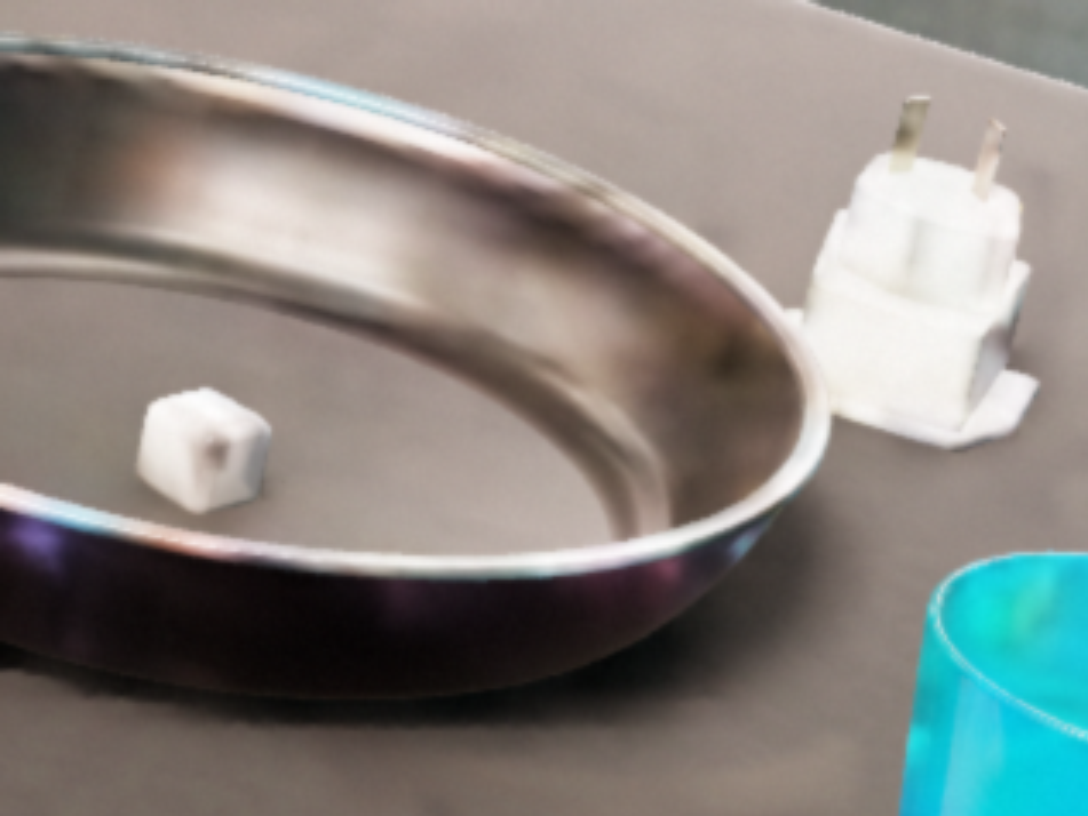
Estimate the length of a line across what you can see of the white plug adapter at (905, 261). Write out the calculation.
Real size ≈ 6.4 cm
Opposite edges: (895, 144), (921, 441)
Size in the image = √((921 - 895)² + (441 - 144)²) = 298 px
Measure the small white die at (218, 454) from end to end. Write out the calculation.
Real size ≈ 2.3 cm
Opposite edges: (140, 439), (263, 464)
Size in the image = √((263 - 140)² + (464 - 439)²) = 126 px
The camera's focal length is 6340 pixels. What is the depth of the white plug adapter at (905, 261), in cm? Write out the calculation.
Distance = focal length · real size / size in the image = 6340 · 6.4 / 298 = 136.2 cm
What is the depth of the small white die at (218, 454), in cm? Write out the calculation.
Distance = focal length · real size / size in the image = 6340 · 2.3 / 126 = 115.7 cm
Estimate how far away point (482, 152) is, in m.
1.295
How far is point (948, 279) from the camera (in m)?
1.315
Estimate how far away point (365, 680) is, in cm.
112.9
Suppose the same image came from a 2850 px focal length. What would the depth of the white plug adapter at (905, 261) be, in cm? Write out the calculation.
Distance = focal length · real size / size in the image = 2850 · 6.4 / 298 = 61.2 cm
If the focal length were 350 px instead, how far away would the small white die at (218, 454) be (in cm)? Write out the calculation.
Distance = focal length · real size / size in the image = 350 · 2.3 / 126 = 6.4 cm
